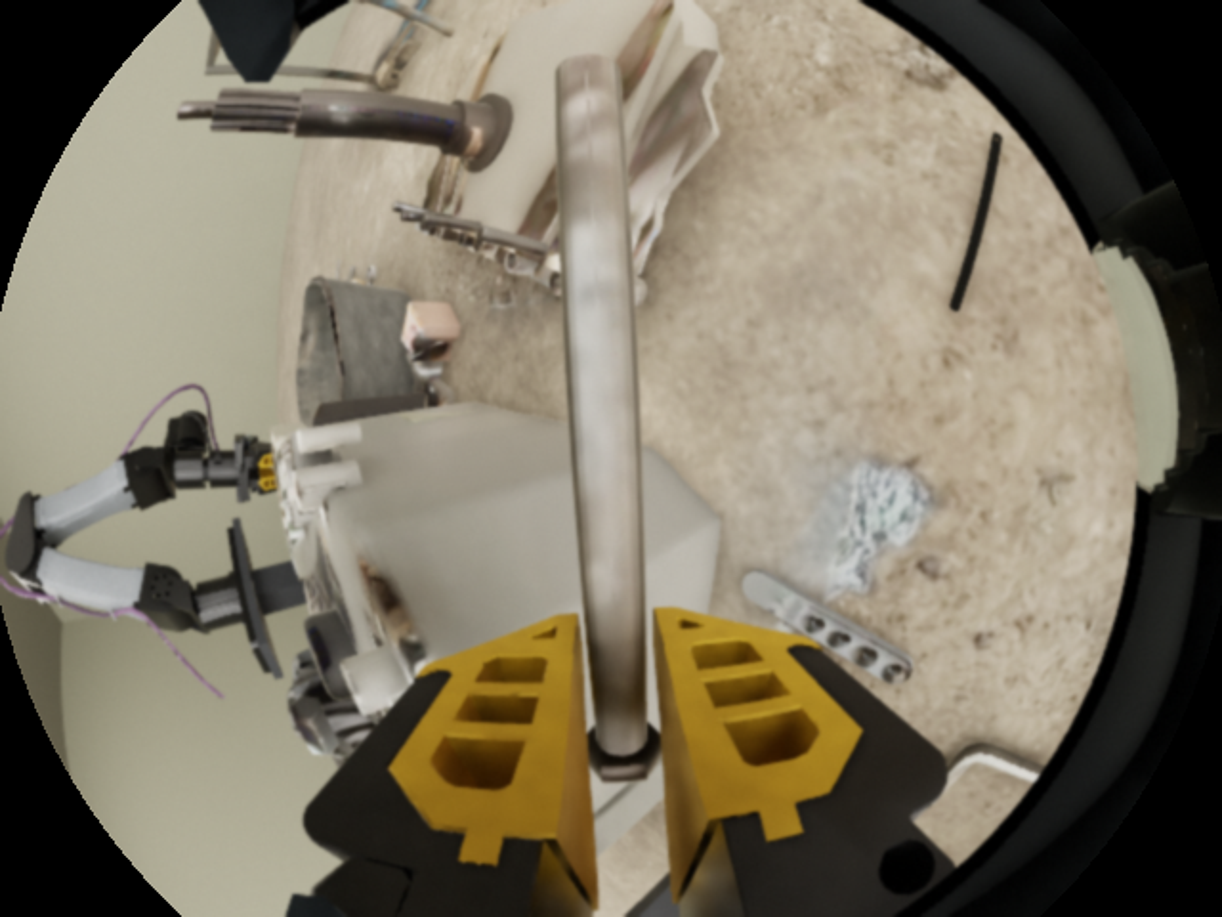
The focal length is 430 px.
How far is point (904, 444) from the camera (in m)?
0.212
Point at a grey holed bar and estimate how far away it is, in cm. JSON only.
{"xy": [787, 608], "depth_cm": 27.0}
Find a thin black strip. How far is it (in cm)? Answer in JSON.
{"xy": [991, 170], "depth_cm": 13.6}
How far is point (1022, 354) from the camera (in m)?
0.154
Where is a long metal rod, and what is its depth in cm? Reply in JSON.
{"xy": [606, 300], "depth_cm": 6.2}
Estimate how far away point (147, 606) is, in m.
0.270
